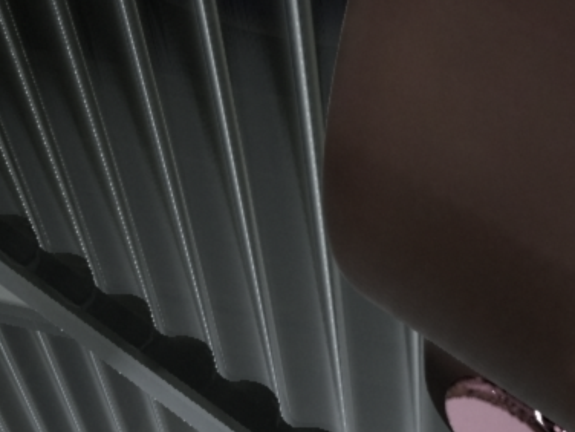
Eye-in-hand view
measured depth of the point at 413,155:
75 millimeters
measured depth of the point at 384,117:
75 millimeters
measured depth of the point at 505,380:
84 millimeters
measured depth of the point at 436,109:
72 millimeters
measured depth of the point at 450,134:
72 millimeters
